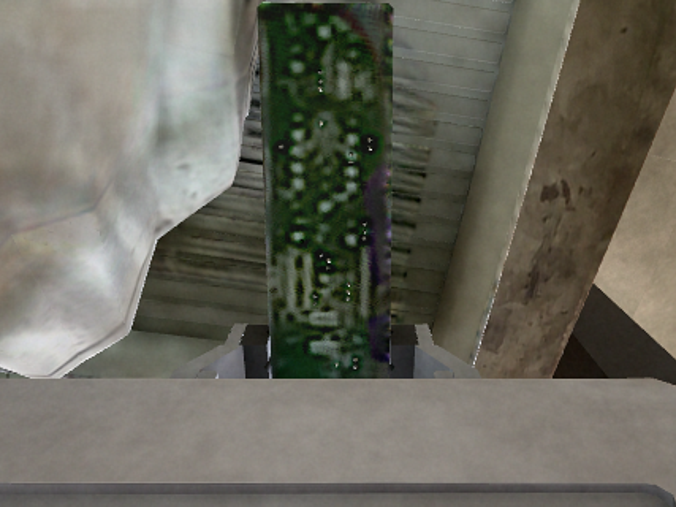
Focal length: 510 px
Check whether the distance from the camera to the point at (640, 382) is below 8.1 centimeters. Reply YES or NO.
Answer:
NO.
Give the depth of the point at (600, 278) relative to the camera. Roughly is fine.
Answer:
About 141 centimeters.
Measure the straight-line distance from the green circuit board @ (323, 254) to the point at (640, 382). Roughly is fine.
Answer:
About 10 centimeters.
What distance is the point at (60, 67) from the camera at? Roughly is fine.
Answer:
About 12 centimeters.
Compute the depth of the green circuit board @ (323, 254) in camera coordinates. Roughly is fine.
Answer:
About 17 centimeters.
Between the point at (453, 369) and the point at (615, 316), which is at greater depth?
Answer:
The point at (615, 316).
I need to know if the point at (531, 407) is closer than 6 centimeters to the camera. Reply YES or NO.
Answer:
NO.
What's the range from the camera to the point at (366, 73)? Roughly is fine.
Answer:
About 16 centimeters.
